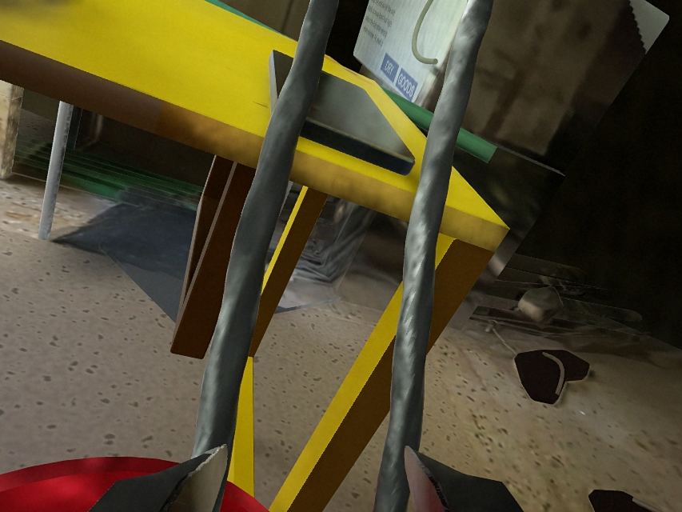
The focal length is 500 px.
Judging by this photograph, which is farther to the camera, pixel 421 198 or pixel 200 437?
pixel 421 198

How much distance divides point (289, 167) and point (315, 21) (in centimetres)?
7.6

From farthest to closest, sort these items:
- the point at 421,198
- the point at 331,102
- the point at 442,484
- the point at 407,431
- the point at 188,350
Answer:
the point at 188,350 → the point at 331,102 → the point at 421,198 → the point at 407,431 → the point at 442,484

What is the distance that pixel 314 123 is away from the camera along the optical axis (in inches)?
8.87

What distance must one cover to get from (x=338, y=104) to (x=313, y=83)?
0.07 meters

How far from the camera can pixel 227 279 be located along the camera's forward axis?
0.18m

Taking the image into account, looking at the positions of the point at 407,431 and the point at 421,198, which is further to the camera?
the point at 421,198

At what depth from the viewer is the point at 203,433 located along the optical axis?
16.4 centimetres

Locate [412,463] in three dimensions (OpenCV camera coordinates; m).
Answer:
(0.015, 0.044, 0.107)

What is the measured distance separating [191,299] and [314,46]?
0.646 ft

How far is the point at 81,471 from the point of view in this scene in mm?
309

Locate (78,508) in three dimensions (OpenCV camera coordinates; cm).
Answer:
(-17.0, 16.3, 32.1)

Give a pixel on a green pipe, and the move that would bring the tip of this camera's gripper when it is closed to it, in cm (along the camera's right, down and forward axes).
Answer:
(484, 152), offset (23.4, -21.3, 68.3)

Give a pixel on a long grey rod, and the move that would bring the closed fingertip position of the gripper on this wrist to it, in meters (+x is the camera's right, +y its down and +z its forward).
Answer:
(413, 276), offset (0.036, -0.039, 0.088)

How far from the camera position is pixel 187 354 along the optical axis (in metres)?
0.36

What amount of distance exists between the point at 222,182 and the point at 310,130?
1.069 ft

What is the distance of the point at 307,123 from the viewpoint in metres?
0.22

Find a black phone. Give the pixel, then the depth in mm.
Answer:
[333,127], 229 mm

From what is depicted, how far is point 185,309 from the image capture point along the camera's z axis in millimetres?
346

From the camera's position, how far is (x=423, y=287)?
20.6 centimetres
